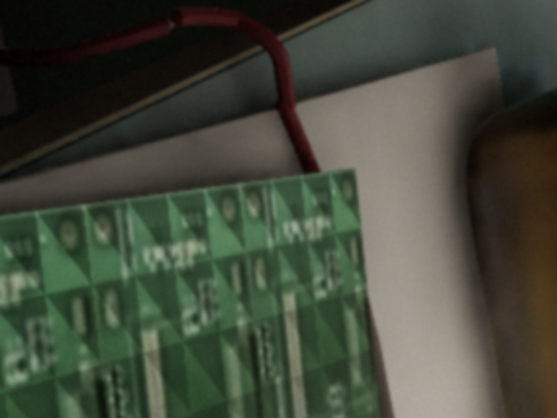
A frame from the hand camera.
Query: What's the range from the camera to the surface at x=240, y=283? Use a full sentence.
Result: The camera is separated from the surface at x=240, y=283 by 242 millimeters.
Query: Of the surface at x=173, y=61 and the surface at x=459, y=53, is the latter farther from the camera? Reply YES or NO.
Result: YES
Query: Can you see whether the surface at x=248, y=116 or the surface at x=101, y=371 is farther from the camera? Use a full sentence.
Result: Depth comparison of the surface at x=248, y=116 and the surface at x=101, y=371: the farther is the surface at x=248, y=116.
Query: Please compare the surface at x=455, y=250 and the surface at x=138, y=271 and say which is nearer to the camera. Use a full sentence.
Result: Between the surface at x=455, y=250 and the surface at x=138, y=271, the one more in the foreground is the surface at x=138, y=271.
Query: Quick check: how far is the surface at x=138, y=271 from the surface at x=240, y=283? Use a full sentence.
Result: Between the surface at x=138, y=271 and the surface at x=240, y=283, the distance is 29 millimeters.
